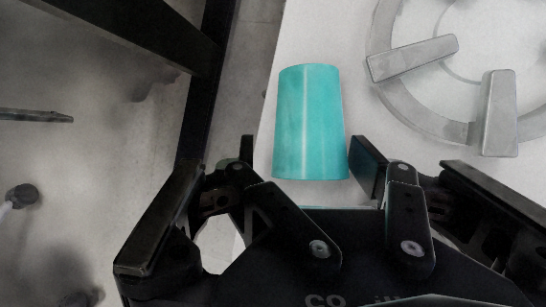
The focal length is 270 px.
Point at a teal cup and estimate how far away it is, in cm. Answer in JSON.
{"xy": [324, 153], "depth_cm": 14.9}
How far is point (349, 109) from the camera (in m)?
0.187
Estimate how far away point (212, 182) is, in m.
0.120
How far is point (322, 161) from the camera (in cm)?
14.9
